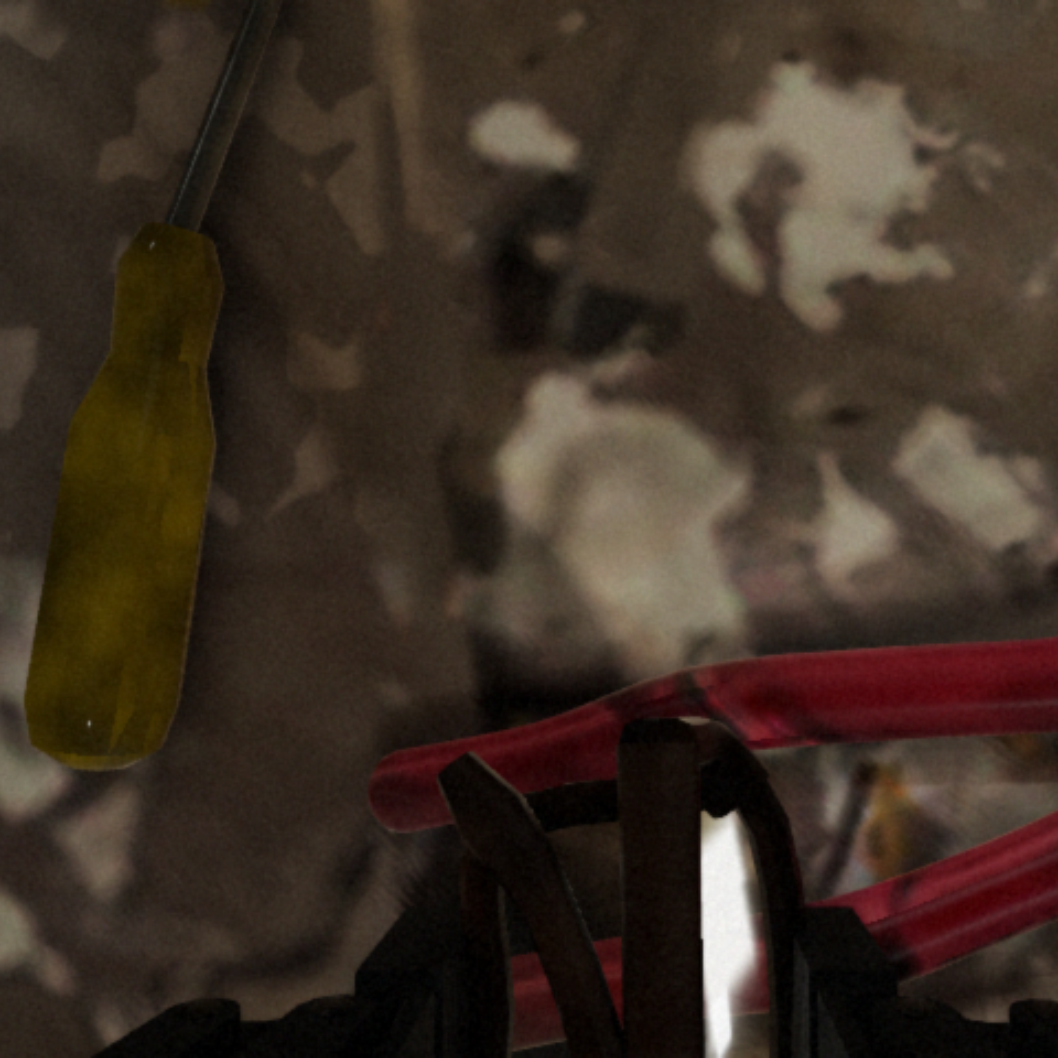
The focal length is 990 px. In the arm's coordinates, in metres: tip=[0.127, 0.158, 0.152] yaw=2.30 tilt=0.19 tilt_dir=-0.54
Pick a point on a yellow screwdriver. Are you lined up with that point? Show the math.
Yellow screwdriver: pixel (106, 660)
Going straight down, the gripper lands at: (708, 825)
Offset right in the image ~ -0.100 m
Offset up in the image ~ 0.029 m
Image right, in the arm's axes = (cos(yaw), sin(yaw)) = (cos(2.30), sin(2.30)) = (-0.666, 0.746)
Image up, in the arm's axes = (-sin(yaw), cos(yaw)) = (-0.746, -0.666)
Move = offset right * image right + offset up * image up = -0.100 * (-0.666, 0.746) + 0.029 * (-0.746, -0.666) = (0.045, -0.094) m
New position = tip + move = (0.127, 0.158) + (0.045, -0.094) = (0.172, 0.064) m
Distance to move = sqrt(0.045**2 + (-0.094)**2) = 0.104 m
Lined up (within 0.02 m)? 0.104 >= 0.02, so no
